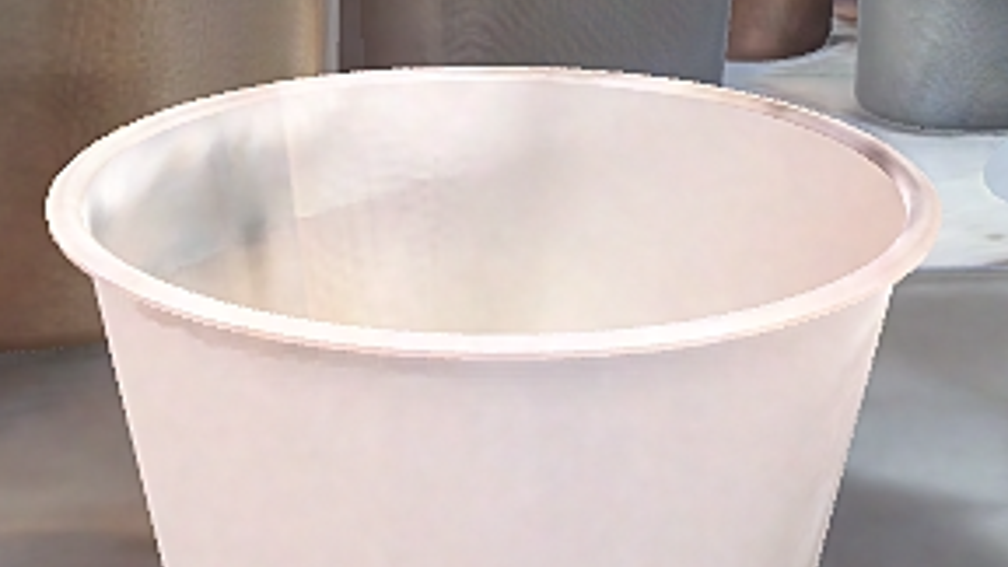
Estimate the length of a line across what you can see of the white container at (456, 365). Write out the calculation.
True span ≈ 13.3 cm
Edges: (129, 432), (854, 432)
Span in pixels = 854 - 129 = 725 px
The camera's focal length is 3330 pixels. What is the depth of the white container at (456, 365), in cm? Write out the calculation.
Depth = focal length * true span / span in pixels = 3330 * 13.3 / 725 = 61.1 cm
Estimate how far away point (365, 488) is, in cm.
58.1
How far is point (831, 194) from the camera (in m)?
0.670
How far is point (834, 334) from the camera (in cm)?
59.3
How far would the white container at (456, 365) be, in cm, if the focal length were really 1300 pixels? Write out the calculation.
Depth = focal length * true span / span in pixels = 1300 * 13.3 / 725 = 23.8 cm
